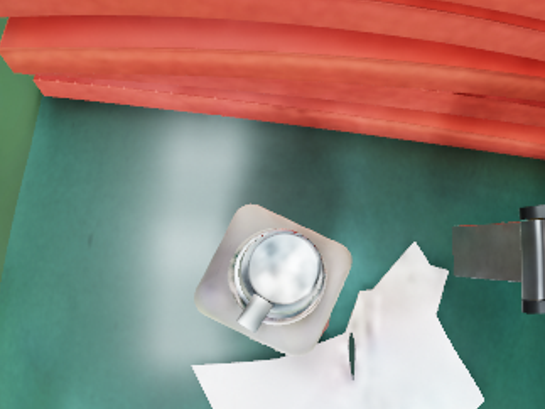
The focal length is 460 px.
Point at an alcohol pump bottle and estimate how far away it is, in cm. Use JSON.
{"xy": [287, 337], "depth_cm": 17.4}
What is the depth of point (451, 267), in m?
0.27
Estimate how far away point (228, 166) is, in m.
0.29
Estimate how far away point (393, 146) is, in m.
0.30
